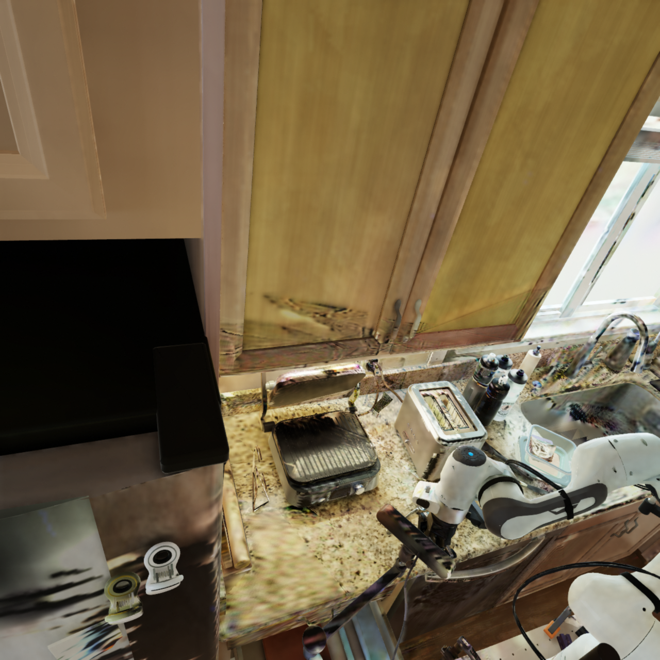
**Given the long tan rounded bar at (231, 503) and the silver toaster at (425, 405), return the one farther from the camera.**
The silver toaster, it's more distant.

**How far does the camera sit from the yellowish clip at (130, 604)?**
464 mm from the camera.

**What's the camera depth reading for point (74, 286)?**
562 mm, roughly.

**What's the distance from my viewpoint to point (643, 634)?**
That's 828 mm.

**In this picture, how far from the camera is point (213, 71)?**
Estimated at 364 mm.

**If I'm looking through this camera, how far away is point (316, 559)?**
Maybe 1184 mm.

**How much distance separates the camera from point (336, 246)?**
Depth: 868 mm.

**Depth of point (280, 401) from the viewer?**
1413 mm, roughly.

